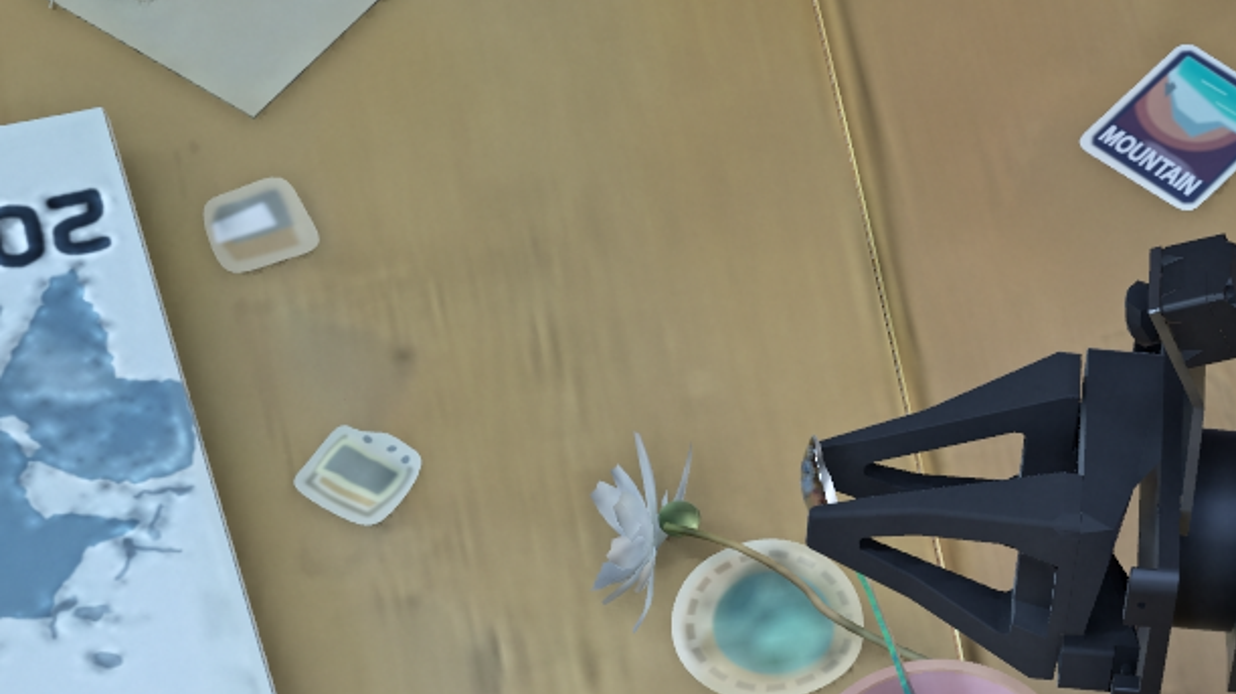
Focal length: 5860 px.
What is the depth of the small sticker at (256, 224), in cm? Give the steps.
Physical span ≈ 3.4 cm
Endpoints: (210, 240), (305, 209)
Span in the image = sqrt((305 - 210)^2 + (240 - 209)^2) = 100 px
Depth = focal length * physical span / span in the image = 5860 * 3.4 / 100 = 199.2 cm
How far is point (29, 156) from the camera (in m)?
1.943
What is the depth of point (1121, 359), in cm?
164.7
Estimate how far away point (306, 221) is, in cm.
196.8
